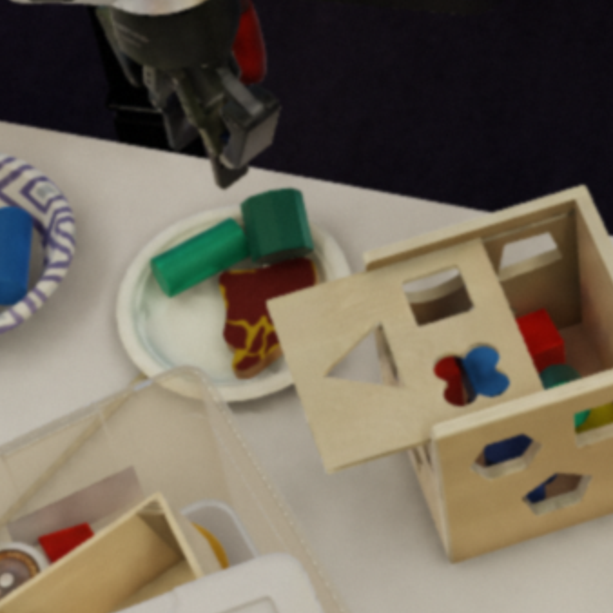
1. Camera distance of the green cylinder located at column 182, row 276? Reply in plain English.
1.76 m or so.
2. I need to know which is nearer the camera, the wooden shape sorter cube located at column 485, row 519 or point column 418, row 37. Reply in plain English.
That's the wooden shape sorter cube located at column 485, row 519.
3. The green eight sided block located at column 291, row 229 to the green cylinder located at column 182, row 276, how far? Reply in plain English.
roughly 0.08 m
